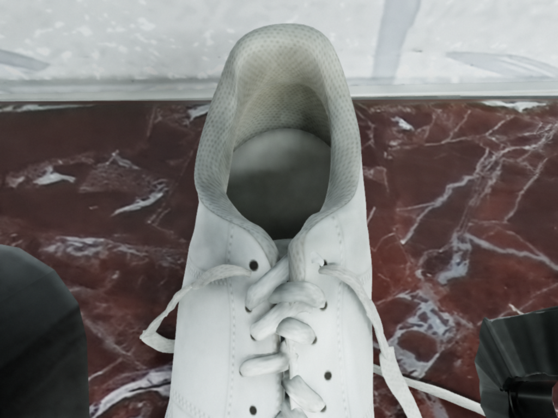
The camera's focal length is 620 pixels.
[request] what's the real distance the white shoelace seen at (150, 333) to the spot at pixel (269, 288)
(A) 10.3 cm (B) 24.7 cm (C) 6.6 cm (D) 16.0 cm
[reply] A
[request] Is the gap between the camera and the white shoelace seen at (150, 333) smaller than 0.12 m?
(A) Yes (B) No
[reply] B
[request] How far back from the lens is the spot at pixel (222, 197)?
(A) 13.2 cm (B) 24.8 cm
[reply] B
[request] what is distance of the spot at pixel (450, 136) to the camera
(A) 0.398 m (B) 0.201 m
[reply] A
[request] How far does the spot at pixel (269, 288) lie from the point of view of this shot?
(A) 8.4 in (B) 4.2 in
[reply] A
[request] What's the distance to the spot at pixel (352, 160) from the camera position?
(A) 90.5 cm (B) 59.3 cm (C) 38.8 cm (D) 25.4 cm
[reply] D
